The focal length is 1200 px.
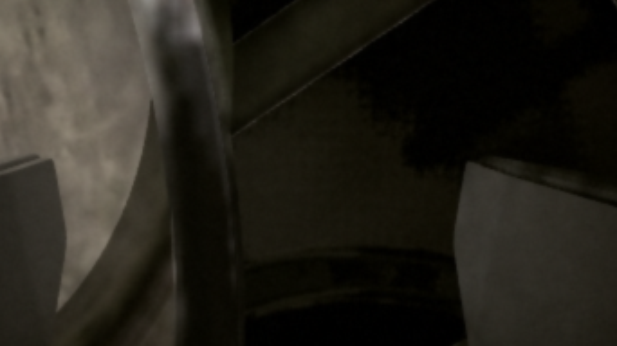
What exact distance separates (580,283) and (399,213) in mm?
149

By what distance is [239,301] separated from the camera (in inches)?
2.86

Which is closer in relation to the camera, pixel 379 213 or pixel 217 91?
pixel 217 91

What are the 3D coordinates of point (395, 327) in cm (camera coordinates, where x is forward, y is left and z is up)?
(22.5, -1.6, -2.9)

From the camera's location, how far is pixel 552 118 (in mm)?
216

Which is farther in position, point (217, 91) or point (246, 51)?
point (246, 51)

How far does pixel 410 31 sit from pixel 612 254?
0.487 feet

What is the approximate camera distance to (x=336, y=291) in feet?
0.736

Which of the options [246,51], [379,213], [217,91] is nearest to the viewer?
[217,91]

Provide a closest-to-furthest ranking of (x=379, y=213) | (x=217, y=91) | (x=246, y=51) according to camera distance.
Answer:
1. (x=217, y=91)
2. (x=246, y=51)
3. (x=379, y=213)

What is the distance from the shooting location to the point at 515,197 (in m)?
0.089

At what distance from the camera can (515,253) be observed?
90 millimetres

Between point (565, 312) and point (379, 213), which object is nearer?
point (565, 312)

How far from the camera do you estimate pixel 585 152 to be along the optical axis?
217 mm

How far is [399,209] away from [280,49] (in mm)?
78

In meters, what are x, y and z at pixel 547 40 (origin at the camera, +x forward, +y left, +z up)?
(0.212, -0.042, 0.023)

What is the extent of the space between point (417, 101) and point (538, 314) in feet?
0.442

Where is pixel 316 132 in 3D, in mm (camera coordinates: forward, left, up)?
(220, -1, 7)

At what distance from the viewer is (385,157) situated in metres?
0.221

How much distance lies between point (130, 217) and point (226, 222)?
8.7 centimetres

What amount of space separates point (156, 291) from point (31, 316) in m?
0.057

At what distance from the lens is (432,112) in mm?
218

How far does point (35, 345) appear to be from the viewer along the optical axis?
0.101m
